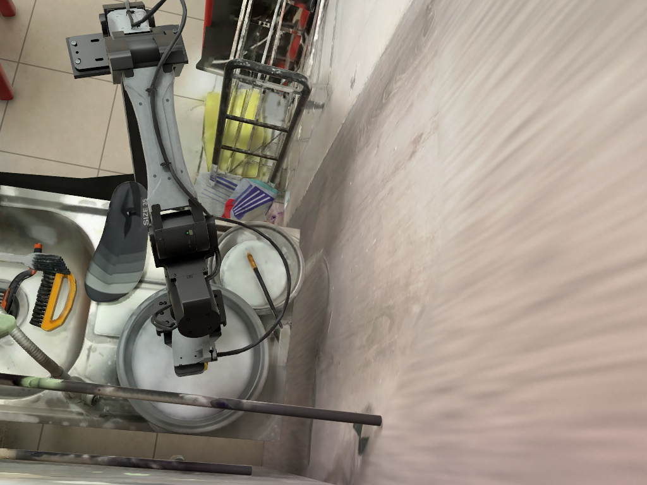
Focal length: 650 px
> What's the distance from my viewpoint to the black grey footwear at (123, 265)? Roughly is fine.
Approximately 44 in
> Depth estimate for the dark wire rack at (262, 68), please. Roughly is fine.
Approximately 51 in
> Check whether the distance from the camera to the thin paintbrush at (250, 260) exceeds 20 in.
Yes
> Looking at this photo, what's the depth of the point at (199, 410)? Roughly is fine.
Approximately 40 in
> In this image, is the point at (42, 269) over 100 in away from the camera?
No
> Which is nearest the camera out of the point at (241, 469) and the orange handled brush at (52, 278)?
The point at (241, 469)
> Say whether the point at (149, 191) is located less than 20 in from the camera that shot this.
No
